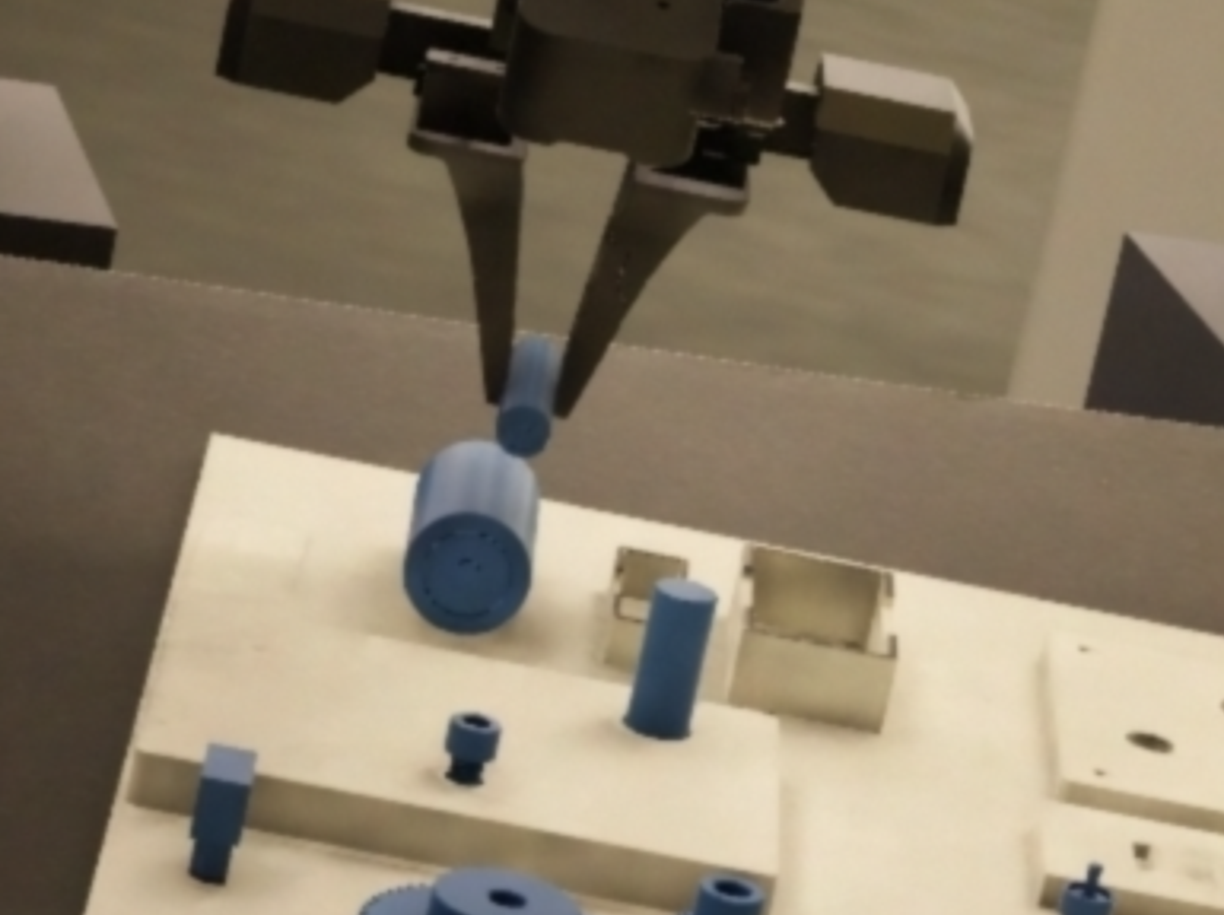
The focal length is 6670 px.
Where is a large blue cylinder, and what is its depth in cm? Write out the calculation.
Position in the image: (491, 487)
Edge pixels: (407, 531), (533, 544)
Size in the image = √((533 - 407)² + (544 - 531)²) = 127 px
True size ≈ 3.2 cm
Depth = focal length · true size / size in the image = 6670 · 3.2 / 127 = 168.1 cm
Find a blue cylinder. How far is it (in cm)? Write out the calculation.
Position in the image: (656, 687)
Edge pixels: (653, 739), (688, 582)
Size in the image = √((688 - 653)² + (739 - 582)²) = 161 px
True size ≈ 3.9 cm
Depth = focal length · true size / size in the image = 6670 · 3.9 / 161 = 161.6 cm
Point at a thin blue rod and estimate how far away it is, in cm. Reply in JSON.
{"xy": [516, 424], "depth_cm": 166.3}
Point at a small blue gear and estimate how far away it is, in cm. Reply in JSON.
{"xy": [726, 907], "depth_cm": 148.9}
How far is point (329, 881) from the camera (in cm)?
150.5
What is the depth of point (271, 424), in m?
1.822
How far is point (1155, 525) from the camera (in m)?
1.901
